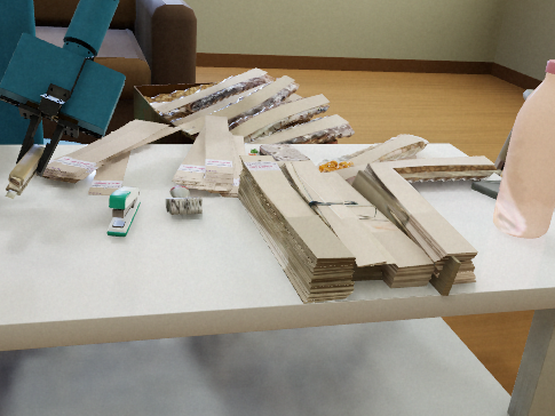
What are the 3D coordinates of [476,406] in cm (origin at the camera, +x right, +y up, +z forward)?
(31.8, -31.7, 110.2)

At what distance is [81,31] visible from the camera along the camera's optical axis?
3.187 feet

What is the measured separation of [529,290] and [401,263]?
0.175 metres

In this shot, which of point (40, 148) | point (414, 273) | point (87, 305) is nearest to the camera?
point (87, 305)

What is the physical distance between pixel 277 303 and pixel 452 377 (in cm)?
51.3

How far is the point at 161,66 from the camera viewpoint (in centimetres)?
238.3

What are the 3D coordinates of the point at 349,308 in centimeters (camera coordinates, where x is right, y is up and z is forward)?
(8.4, -11.7, 81.4)

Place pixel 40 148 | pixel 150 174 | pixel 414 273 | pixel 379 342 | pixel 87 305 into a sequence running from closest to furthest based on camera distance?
pixel 87 305 < pixel 414 273 < pixel 40 148 < pixel 150 174 < pixel 379 342

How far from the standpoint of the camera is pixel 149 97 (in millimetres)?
1783

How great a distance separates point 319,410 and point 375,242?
33.9 cm

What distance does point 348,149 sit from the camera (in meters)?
1.368

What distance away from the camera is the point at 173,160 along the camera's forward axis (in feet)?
4.021

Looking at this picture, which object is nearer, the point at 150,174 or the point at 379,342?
the point at 150,174

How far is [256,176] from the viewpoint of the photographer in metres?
1.010

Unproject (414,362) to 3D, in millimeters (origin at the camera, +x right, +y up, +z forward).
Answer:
(238, -269, 1205)

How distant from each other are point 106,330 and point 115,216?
21.9 centimetres

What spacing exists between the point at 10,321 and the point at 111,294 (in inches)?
4.40

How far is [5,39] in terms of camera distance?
4.597 feet

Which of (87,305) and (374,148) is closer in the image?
(87,305)

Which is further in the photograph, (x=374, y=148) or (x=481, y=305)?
(x=374, y=148)

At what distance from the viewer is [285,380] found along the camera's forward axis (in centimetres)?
113.1

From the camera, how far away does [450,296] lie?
2.775 feet

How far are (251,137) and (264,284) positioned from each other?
670mm
